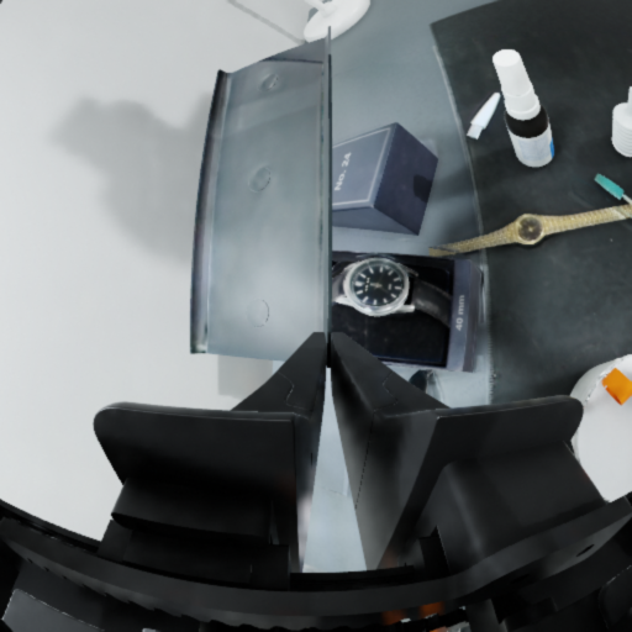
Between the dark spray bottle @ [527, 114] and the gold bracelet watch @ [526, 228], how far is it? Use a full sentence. The estimated distance from the dark spray bottle @ [527, 114] to the gold bracelet watch @ [526, 228] is 83 millimeters.
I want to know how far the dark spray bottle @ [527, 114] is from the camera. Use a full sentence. Relative to the camera, the dark spray bottle @ [527, 114] sits at a depth of 153 millimeters.
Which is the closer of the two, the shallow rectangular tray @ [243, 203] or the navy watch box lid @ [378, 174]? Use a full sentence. When the shallow rectangular tray @ [243, 203] and the navy watch box lid @ [378, 174] are compared by distance to the camera, the closer is the shallow rectangular tray.
